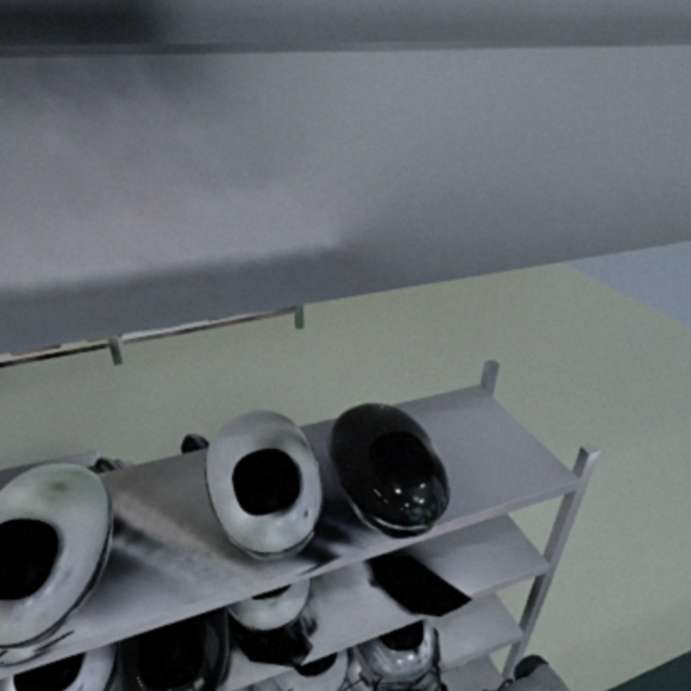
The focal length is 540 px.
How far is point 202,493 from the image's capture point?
1644mm

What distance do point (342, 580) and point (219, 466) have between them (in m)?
0.72

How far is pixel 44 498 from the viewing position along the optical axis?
4.281ft

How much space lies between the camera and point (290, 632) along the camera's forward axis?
1689mm

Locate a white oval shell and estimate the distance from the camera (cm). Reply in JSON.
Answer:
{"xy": [259, 473], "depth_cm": 142.5}

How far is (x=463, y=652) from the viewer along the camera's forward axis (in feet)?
6.92

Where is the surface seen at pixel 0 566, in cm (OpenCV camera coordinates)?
(-77.9, 50.6, 118.1)

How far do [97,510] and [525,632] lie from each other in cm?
178.9

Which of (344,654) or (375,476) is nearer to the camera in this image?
(375,476)

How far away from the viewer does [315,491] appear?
145.9 centimetres

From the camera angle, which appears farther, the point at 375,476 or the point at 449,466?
the point at 449,466

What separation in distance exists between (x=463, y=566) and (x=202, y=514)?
0.98 m

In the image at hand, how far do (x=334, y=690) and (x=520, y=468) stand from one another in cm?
103.1

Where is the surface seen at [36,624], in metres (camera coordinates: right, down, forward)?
(-0.694, 0.631, 1.169)

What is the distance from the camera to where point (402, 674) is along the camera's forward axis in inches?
72.61

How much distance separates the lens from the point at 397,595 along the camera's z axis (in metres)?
1.81

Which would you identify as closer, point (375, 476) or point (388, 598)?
point (375, 476)

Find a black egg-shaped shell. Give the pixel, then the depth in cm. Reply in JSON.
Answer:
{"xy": [395, 497], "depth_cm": 144.7}

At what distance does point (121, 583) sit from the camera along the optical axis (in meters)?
1.37
